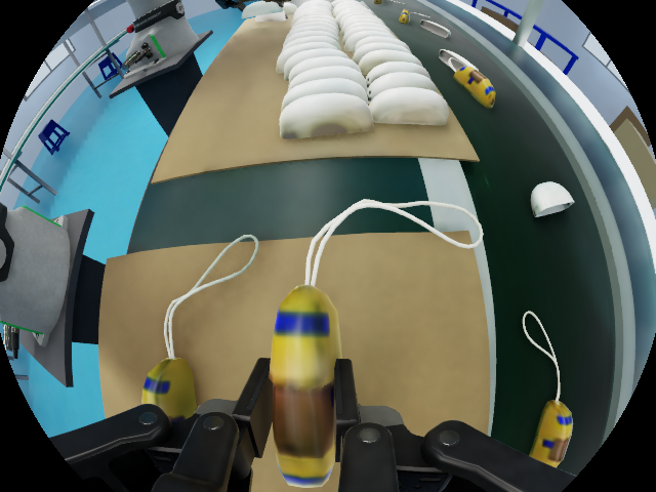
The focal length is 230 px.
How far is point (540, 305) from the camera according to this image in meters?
0.169

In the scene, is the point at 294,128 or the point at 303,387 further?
the point at 294,128

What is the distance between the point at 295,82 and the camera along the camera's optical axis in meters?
0.209

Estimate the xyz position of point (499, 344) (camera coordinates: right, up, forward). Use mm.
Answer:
(157, -90, 160)

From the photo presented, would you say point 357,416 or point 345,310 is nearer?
point 357,416

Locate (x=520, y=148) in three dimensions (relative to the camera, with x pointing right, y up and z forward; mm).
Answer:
(289, 147, 246)

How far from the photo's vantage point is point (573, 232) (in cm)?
19.8

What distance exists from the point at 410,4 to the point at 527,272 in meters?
1.158

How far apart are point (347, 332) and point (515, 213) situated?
0.752ft

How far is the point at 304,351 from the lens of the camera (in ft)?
0.227

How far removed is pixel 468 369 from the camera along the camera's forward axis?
0.450ft

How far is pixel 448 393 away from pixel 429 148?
222mm

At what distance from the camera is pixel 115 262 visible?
0.555 ft

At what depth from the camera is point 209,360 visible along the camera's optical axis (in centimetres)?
14.3

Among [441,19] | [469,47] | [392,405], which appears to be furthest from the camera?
[441,19]

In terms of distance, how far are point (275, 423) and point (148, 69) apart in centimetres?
67.4

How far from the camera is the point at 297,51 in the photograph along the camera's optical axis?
0.773ft

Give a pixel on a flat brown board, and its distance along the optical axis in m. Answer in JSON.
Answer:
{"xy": [228, 135], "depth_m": 0.218}

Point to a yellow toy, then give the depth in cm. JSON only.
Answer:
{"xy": [482, 88], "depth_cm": 25.9}
